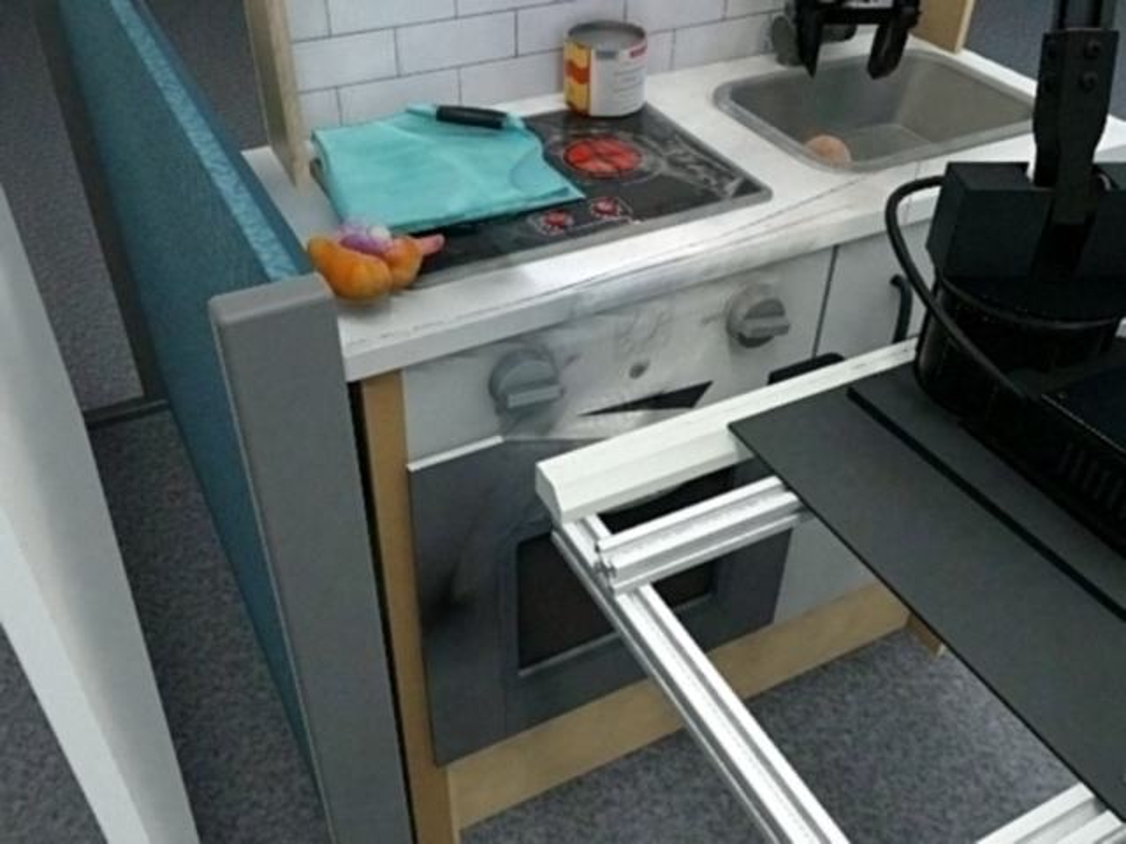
between the turquoise folded cloth and the orange toy at 370,269 which is further from camera
A. the turquoise folded cloth B. the orange toy

A

1.4 inches: is the can wider than that?
A. No B. Yes

B

Tell me the distance from the viewpoint to the can.
A. 83 inches B. 31 inches C. 51 inches D. 19 inches

B

